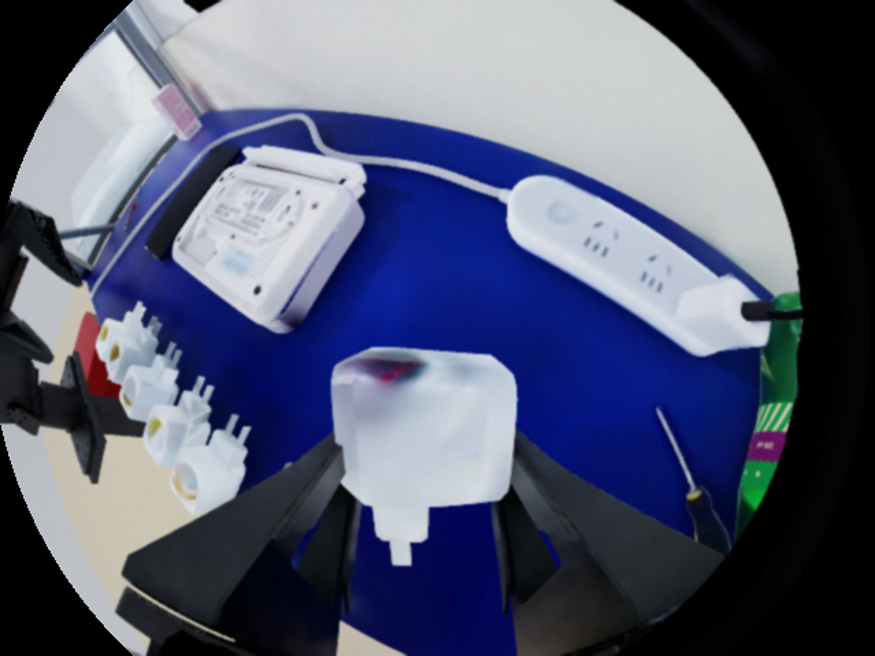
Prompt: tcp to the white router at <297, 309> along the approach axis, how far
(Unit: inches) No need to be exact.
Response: 4 in

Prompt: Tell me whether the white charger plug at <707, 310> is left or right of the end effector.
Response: right

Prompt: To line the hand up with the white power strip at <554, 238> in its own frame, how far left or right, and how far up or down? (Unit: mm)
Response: 79 mm right; 50 mm up

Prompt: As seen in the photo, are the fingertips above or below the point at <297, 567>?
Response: above

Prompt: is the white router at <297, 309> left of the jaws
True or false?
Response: true

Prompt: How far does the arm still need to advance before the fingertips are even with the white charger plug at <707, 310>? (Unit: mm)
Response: 33 mm

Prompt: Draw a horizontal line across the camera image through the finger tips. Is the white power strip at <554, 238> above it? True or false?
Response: true

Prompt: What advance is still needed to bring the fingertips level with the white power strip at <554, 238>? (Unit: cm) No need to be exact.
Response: 11 cm

